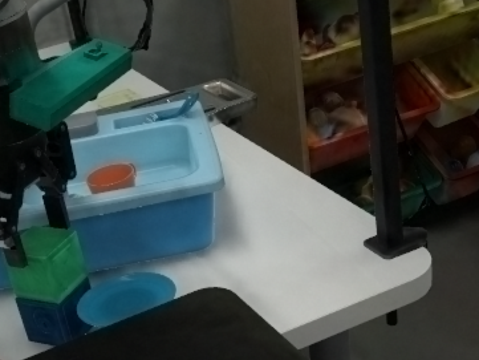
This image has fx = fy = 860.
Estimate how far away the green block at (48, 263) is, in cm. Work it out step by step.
Physical size ≈ 7.4 cm
Edge pixels: (9, 274), (81, 255)
Size in pixels = √((81 − 9)² + (274 − 255)²) = 74 px
Depth = focal length × physical size / size in pixels = 860 × 7.4 / 74 = 86.0 cm
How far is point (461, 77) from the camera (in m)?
2.08
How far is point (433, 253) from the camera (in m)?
2.12
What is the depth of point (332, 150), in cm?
190.6
